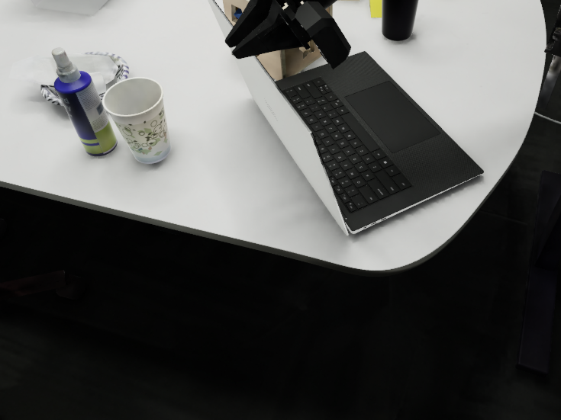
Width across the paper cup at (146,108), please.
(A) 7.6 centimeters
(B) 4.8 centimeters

A

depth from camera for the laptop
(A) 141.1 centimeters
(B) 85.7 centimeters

B

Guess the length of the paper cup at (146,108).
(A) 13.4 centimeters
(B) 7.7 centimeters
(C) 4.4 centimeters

A

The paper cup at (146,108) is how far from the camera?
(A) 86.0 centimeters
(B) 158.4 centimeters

A

